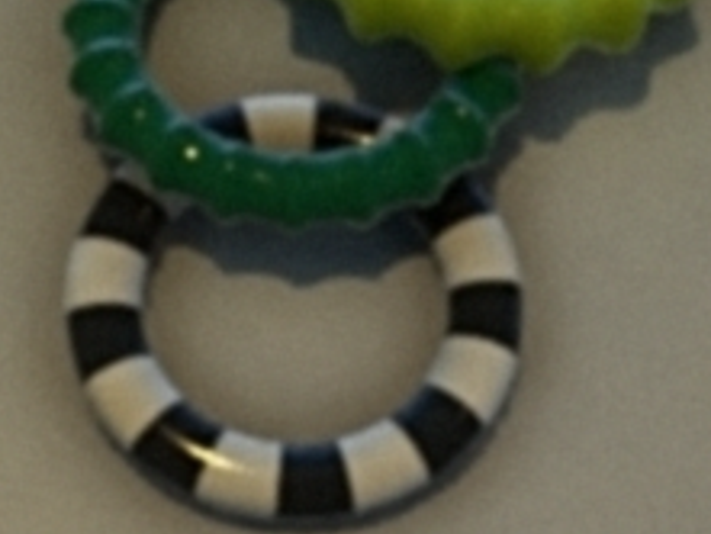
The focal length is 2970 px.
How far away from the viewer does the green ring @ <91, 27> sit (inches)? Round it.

16

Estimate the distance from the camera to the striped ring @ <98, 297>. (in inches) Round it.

15

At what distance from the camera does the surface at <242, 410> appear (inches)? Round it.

16

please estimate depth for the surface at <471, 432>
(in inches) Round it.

15

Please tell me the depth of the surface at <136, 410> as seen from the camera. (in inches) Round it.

15

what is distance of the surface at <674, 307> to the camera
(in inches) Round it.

16

